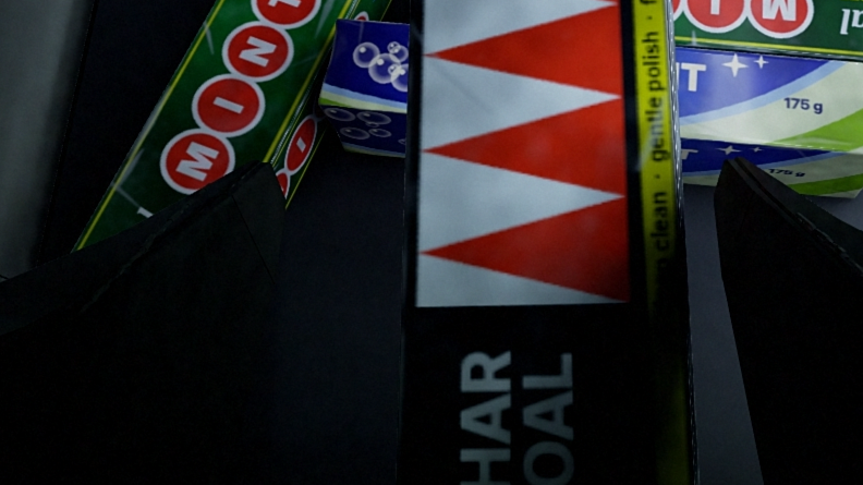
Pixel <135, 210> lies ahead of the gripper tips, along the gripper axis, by 9.9 cm.
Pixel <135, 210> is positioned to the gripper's left.
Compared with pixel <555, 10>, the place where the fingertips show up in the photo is lower.
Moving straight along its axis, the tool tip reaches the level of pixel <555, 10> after 3.1 cm.
